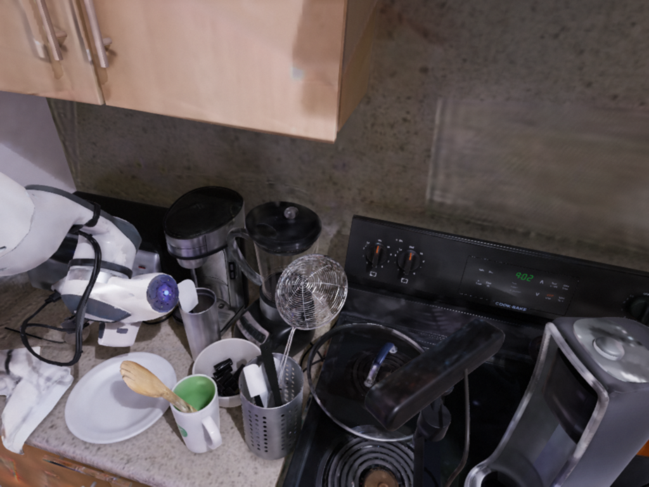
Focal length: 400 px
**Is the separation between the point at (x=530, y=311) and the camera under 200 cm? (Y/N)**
Y

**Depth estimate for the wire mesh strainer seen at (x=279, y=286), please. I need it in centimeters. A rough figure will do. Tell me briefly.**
Around 80 cm.

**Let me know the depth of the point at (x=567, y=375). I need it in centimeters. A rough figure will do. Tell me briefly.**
It's about 51 cm away.

